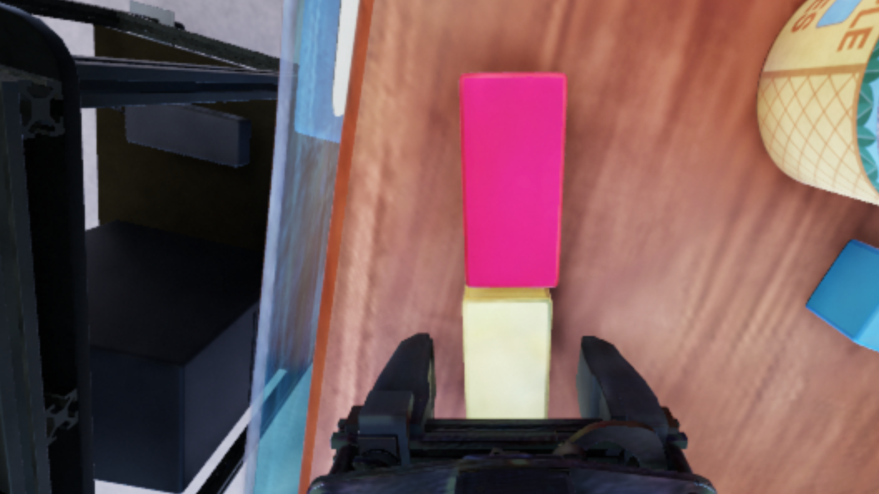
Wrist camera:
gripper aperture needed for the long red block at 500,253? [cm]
2.9 centimetres

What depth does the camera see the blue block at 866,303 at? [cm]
16.2 centimetres

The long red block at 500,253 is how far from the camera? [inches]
5.9 inches

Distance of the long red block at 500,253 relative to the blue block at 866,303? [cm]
12.0 centimetres

